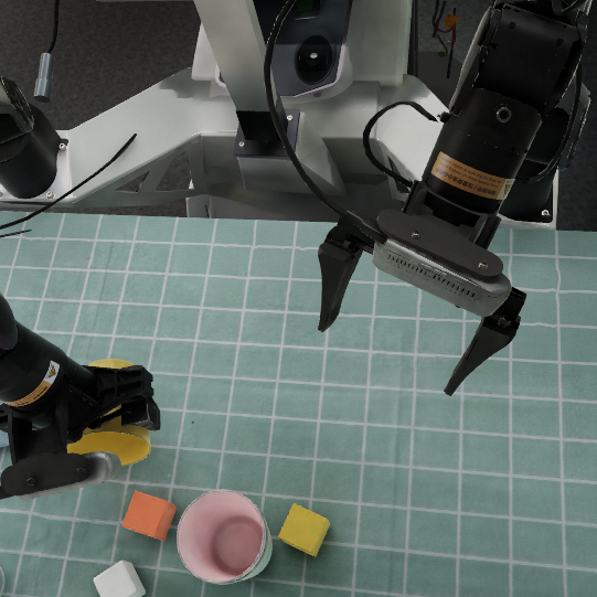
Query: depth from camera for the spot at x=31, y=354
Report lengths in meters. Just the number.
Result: 0.570
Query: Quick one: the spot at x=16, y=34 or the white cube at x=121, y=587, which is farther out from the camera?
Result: spot at x=16, y=34
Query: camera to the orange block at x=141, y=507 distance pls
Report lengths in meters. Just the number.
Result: 0.738
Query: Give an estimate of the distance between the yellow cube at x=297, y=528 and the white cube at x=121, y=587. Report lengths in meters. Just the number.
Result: 0.173
